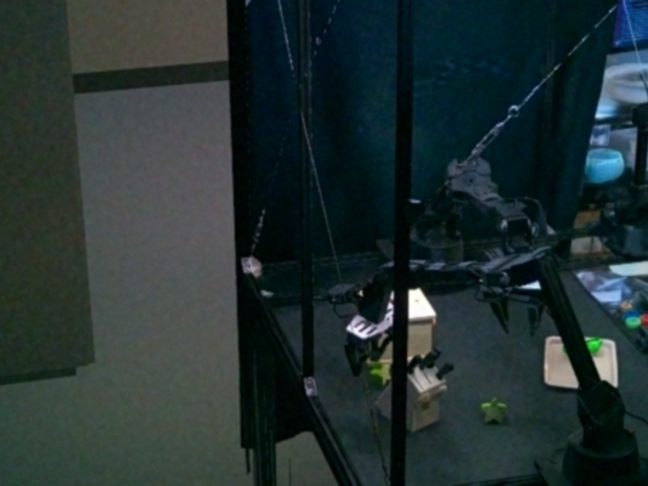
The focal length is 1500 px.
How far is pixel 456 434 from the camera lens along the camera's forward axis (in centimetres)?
292.3

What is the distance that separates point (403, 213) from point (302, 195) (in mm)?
597

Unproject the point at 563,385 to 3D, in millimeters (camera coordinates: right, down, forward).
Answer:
(488, 291, 3070)

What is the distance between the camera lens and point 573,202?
3.812 meters

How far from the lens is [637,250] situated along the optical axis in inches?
143.21

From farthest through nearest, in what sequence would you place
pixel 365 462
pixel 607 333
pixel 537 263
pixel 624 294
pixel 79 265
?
pixel 79 265 → pixel 624 294 → pixel 607 333 → pixel 365 462 → pixel 537 263

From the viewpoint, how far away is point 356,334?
290.0cm

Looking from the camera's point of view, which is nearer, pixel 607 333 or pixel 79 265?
pixel 607 333

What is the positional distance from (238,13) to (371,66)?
0.361 meters

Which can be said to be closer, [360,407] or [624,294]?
[360,407]

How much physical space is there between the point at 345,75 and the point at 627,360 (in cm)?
91.4

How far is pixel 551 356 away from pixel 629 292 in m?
0.812

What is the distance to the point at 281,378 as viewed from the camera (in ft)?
12.390

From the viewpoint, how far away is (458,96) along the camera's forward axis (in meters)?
3.601

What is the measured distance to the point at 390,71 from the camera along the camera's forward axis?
3.540 meters

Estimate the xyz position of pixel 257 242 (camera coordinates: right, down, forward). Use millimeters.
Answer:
(-155, -1, 3481)

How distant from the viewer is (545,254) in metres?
2.651
